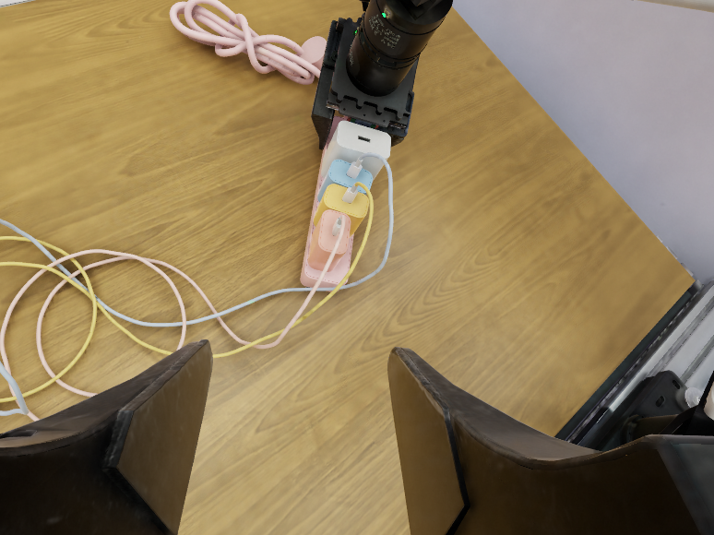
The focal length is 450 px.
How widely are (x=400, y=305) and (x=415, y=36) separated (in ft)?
0.819

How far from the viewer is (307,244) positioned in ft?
1.465

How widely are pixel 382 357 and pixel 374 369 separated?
0.051 feet

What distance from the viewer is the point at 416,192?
0.543 meters

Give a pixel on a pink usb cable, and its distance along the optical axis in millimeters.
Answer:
(136, 257), 384 millimeters

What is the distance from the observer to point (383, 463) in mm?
406

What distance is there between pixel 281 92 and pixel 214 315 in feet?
0.970

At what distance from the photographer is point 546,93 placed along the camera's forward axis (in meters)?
0.705

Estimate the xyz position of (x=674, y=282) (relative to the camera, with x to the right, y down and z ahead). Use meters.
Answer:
(0.416, 0.021, 0.623)

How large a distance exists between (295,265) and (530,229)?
0.308 m

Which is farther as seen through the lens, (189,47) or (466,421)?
(189,47)

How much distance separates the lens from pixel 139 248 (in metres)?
0.410

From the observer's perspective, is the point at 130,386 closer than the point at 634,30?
Yes

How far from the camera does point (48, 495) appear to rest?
0.200 ft

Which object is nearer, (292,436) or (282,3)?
(292,436)

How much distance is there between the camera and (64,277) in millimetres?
364

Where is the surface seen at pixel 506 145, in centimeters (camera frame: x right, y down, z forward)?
(19.9, -16.3, 62.5)

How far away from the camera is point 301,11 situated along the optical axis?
23.66 inches
